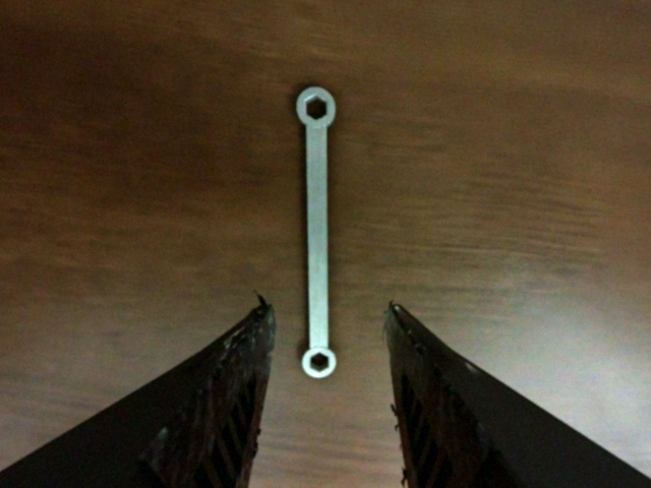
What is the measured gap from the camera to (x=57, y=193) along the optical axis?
16.2 centimetres

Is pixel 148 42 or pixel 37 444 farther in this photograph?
pixel 37 444

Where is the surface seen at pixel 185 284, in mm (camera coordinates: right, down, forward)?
(-82, 24, 166)

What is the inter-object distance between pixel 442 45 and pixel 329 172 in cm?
9.6

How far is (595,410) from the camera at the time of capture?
167mm

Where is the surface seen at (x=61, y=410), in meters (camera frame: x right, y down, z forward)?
(-0.163, 0.104, 0.181)

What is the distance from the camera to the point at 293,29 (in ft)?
0.47

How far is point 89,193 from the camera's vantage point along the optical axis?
161 millimetres

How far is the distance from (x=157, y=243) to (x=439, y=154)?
17.6 centimetres

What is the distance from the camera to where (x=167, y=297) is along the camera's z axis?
0.551ft

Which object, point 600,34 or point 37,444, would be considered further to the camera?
point 37,444

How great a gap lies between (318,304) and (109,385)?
0.14 metres

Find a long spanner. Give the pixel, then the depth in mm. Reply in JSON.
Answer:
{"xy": [316, 155], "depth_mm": 146}

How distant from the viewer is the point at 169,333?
171 millimetres

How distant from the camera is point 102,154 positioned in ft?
0.52

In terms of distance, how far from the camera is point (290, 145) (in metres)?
0.15

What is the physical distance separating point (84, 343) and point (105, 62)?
161mm

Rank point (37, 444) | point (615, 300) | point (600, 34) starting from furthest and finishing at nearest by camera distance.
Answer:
point (37, 444), point (615, 300), point (600, 34)
